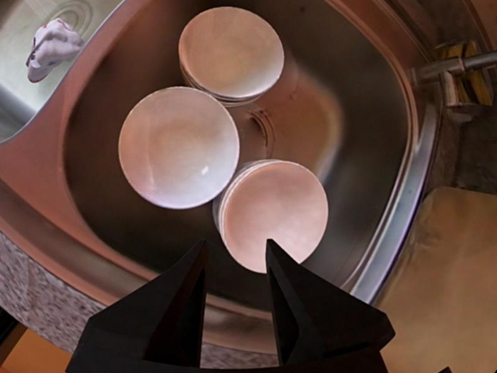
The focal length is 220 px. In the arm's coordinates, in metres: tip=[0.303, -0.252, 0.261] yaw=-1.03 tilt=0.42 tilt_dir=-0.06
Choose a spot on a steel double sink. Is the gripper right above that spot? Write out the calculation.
Steel double sink: at (40, 177)
Where the gripper would land: (200, 191)
Error right in the image ~ -0.150 m
Error up in the image ~ 0.036 m
Image right, in the arm's axes = (cos(yaw), sin(yaw)) = (cos(-1.03), sin(-1.03)) = (0.515, -0.857)
Image up, in the arm's axes = (-sin(yaw), cos(yaw)) = (0.857, 0.515)
Move = error right * image right + error up * image up = -0.150 * (0.515, -0.857) + 0.036 * (0.857, 0.515) = (-0.046, 0.147) m
Target = tip + move = (0.303, -0.252) + (-0.046, 0.147) = (0.257, -0.105) m
Distance to move = sqrt((-0.046)**2 + 0.147**2) = 0.154 m
Lined up (within 0.02 m)? 0.154 >= 0.02, so no
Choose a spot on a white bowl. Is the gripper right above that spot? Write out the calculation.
White bowl: at (292, 214)
Where the gripper would land: (200, 191)
Error right in the image ~ 0.102 m
Error up in the image ~ -0.021 m
Image right, in the arm's axes = (cos(yaw), sin(yaw)) = (cos(-1.03), sin(-1.03)) = (0.515, -0.857)
Image up, in the arm's axes = (-sin(yaw), cos(yaw)) = (0.857, 0.515)
Move = error right * image right + error up * image up = 0.102 * (0.515, -0.857) + (-0.021) * (0.857, 0.515) = (0.035, -0.098) m
Target = tip + move = (0.303, -0.252) + (0.035, -0.098) = (0.338, -0.350) m
Distance to move = sqrt(0.035**2 + (-0.098)**2) = 0.104 m
Lined up (within 0.02 m)? 0.104 >= 0.02, so no
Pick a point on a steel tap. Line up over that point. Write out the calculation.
Steel tap: at (454, 70)
Where the gripper would land: (200, 191)
Error right in the image ~ 0.260 m
Error up in the image ~ 0.154 m
Image right, in the arm's axes = (cos(yaw), sin(yaw)) = (cos(-1.03), sin(-1.03)) = (0.515, -0.857)
Image up, in the arm's axes = (-sin(yaw), cos(yaw)) = (0.857, 0.515)
Move = error right * image right + error up * image up = 0.260 * (0.515, -0.857) + 0.154 * (0.857, 0.515) = (0.266, -0.144) m
Target = tip + move = (0.303, -0.252) + (0.266, -0.144) = (0.569, -0.396) m
Distance to move = sqrt(0.266**2 + (-0.144)**2) = 0.302 m
Already lined up (within 0.02 m)? 0.302 >= 0.02, so no
